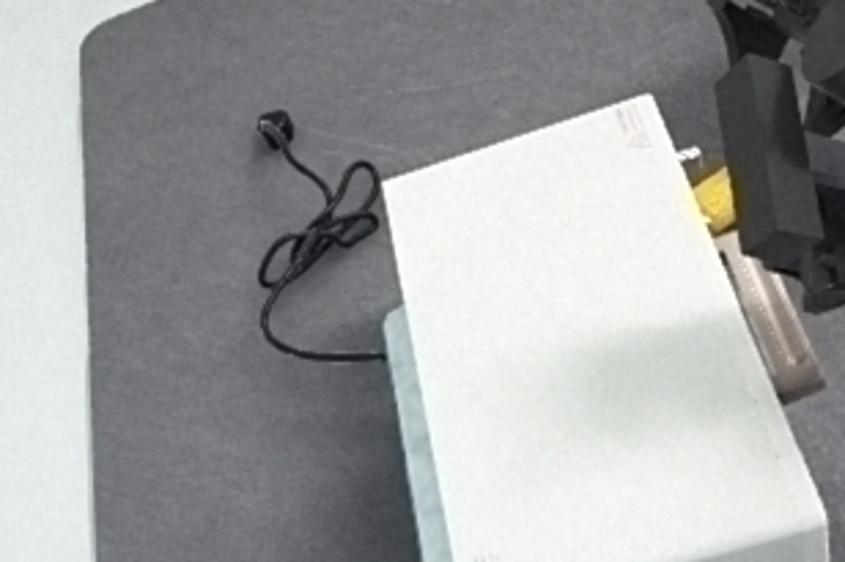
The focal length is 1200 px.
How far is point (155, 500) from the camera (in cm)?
103.0
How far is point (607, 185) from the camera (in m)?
0.809
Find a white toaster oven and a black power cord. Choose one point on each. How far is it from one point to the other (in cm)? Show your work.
White toaster oven: at (643, 555), depth: about 64.9 cm
Black power cord: at (275, 121), depth: about 122.8 cm
Gap in the image plane: about 45.2 cm
Depth gap = 122.8 - 64.9 = 57.9 cm
Total distance = sqrt(gap in the image plane^2 + depth gap^2) = sqrt(45.2^2 + 57.9^2) = 73.5 cm
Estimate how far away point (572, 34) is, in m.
1.217
